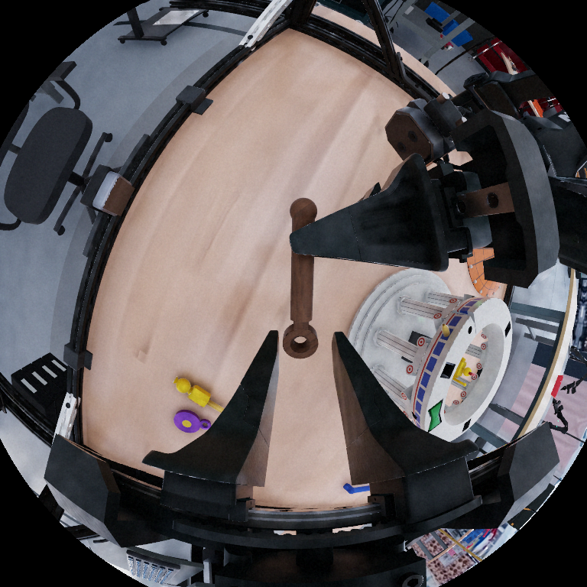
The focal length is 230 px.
[request] I need to know which is nearer the camera, the capital @ (420, 352) or the brown rafter @ (300, 295).
[reply] The brown rafter
[request] I need to know which is nearer the camera, the point at (207, 144) or the white curved block @ (440, 349).
[reply] The white curved block @ (440, 349)
[request] I need to know which is nearer the camera, the point at (228, 244) or the point at (364, 420).
[reply] The point at (364, 420)
[request] I need to know which is nearer the camera, the point at (212, 394) or the point at (293, 289).
[reply] The point at (293, 289)
[request] dist the capital @ (420, 352) to the point at (207, 144)?
[reply] About 33.4cm
[request] distance from camera to the point at (156, 135)?
[reply] About 18.8cm
[request] What's the as-the-crow-flies distance from the brown rafter @ (300, 295) to the point at (228, 244)?
[reply] About 15.1cm
